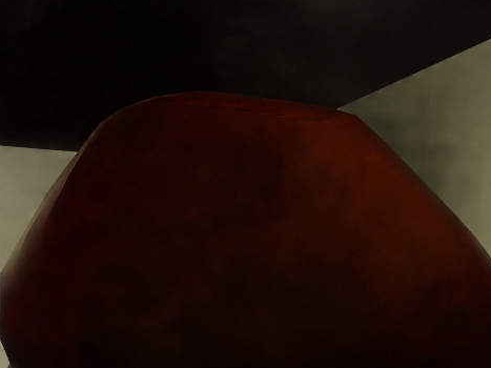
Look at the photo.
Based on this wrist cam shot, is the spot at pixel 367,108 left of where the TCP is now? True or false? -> false
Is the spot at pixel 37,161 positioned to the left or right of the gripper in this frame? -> Going by the photo, left.
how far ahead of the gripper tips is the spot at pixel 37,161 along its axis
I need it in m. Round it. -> About 0.09m.
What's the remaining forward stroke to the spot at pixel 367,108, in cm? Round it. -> Approximately 11cm.
